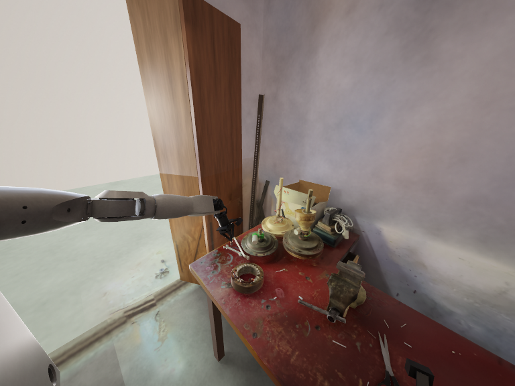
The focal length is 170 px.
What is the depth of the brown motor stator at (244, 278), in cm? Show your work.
Actual size: about 13.8 cm
Opposite edges: (231, 278), (263, 278)
Size in the image = 263 - 231 = 32 px
Distance = focal length * actual size / size in the image = 170 * 13.8 / 32 = 73.3 cm
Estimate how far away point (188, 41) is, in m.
0.939
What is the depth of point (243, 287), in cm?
70.7
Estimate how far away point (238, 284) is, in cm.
71.5
